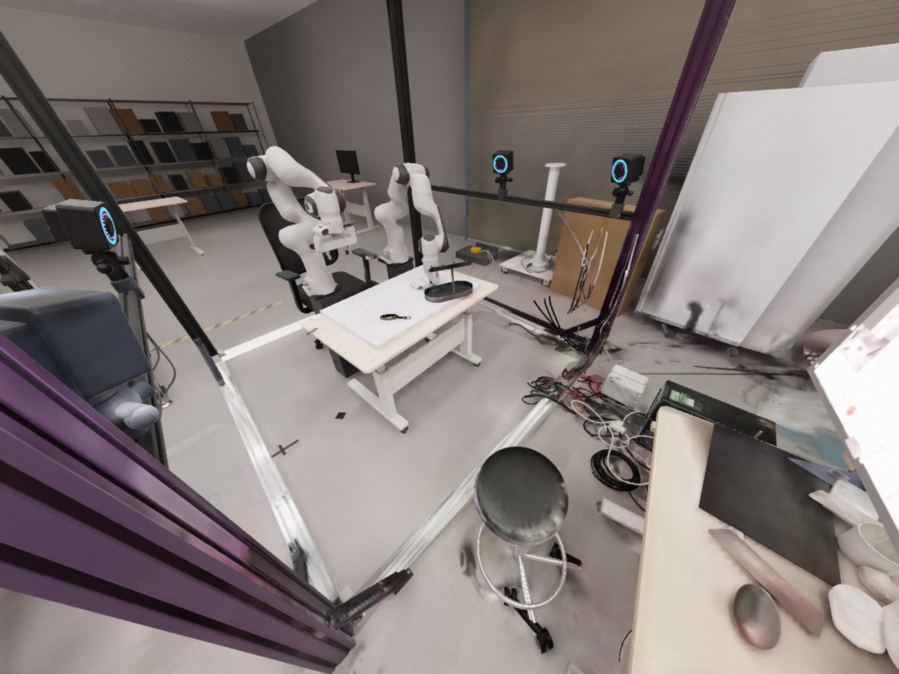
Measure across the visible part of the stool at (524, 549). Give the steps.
Real span ≈ 34.1 cm
Edges: (477, 559), (562, 542)
Span in pixels = √((562 − 477)² + (559 − 542)²) = 87 px
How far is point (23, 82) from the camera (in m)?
1.223
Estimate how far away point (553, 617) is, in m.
1.006
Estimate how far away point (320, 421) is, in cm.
172.1
